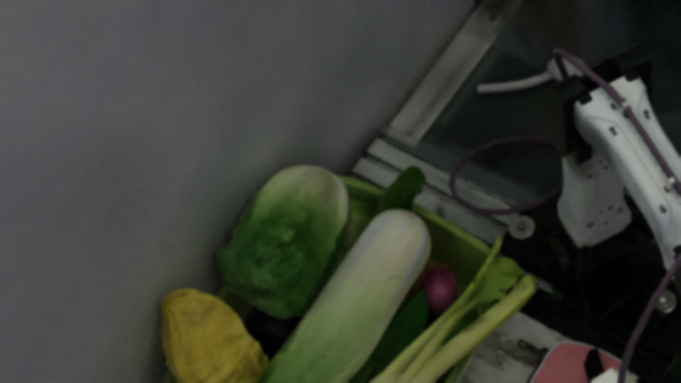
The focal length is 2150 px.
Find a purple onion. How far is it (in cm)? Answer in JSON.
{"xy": [439, 289], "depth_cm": 228.9}
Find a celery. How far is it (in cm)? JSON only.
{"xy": [427, 362], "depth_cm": 219.4}
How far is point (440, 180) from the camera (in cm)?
243.8
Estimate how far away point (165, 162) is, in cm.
209.3
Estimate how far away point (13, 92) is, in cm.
180.5
